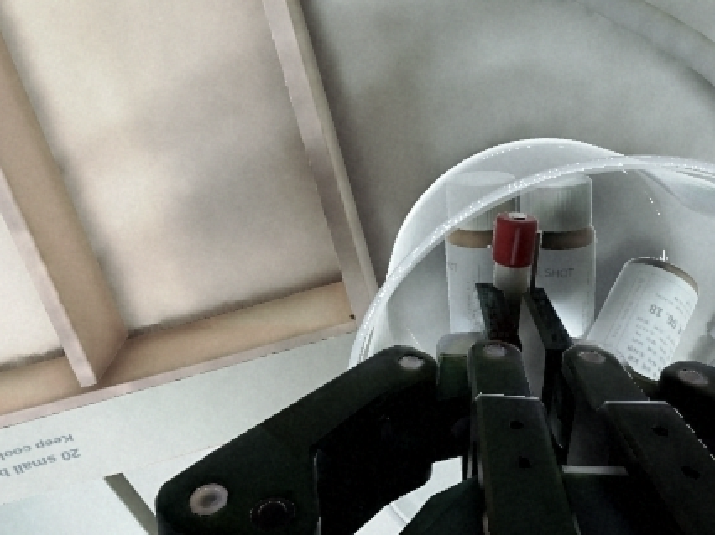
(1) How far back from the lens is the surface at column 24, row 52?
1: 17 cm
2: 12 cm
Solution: 1: 17 cm
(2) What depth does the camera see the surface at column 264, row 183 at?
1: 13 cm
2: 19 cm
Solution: 2: 19 cm
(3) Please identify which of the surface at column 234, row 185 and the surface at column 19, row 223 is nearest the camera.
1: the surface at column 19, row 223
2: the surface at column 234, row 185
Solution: 1: the surface at column 19, row 223
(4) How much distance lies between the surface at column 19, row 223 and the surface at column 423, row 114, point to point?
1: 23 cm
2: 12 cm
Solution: 2: 12 cm
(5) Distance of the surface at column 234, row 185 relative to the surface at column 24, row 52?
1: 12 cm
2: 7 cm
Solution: 2: 7 cm
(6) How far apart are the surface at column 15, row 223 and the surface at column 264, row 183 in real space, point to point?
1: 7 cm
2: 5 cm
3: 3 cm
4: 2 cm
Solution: 1: 7 cm
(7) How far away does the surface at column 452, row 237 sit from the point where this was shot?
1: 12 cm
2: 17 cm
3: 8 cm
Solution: 2: 17 cm
